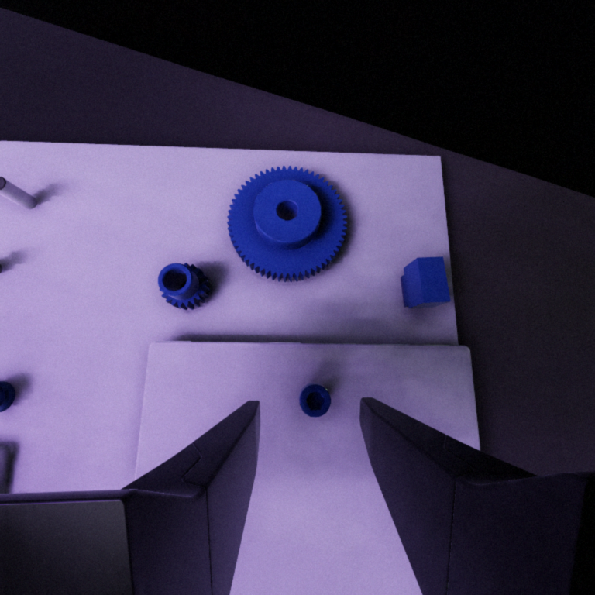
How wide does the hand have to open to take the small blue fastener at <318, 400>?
13 millimetres

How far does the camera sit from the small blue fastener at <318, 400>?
122 millimetres

